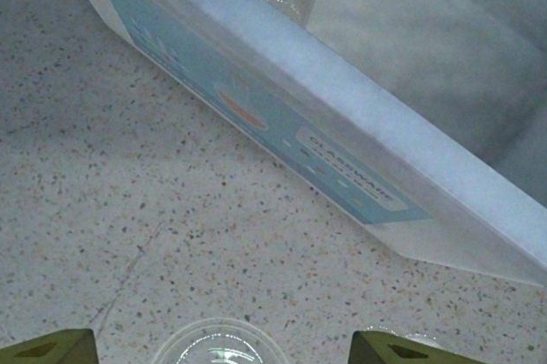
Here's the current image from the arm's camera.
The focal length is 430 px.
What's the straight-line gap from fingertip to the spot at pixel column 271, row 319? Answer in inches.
around 7.2 in
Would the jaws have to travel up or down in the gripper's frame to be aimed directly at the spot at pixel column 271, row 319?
down
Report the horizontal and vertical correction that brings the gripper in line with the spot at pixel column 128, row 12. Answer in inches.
left by 1.9 in and up by 2.4 in
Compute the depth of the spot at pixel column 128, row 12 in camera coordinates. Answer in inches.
around 8.6 in
